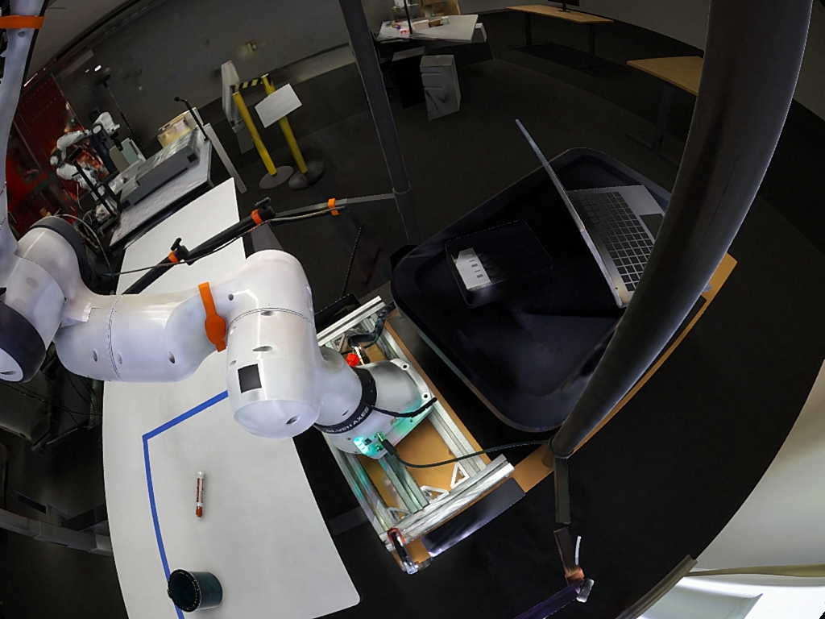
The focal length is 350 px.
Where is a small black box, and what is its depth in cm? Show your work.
Position in the image: (487, 268)
Edge pixels: (453, 276), (543, 247)
Span in the image = √((543 − 453)² + (276 − 247)²) = 95 px
Physical span ≈ 16.2 cm
Depth = focal length × physical span ÷ span in the image = 350 × 16.2 ÷ 95 = 59.7 cm
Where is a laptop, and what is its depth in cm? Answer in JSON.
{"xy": [621, 239], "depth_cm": 57.6}
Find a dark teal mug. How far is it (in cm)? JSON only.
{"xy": [181, 593], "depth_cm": 49.6}
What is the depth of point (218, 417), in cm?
82.1
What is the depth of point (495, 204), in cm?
67.6
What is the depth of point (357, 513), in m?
1.272
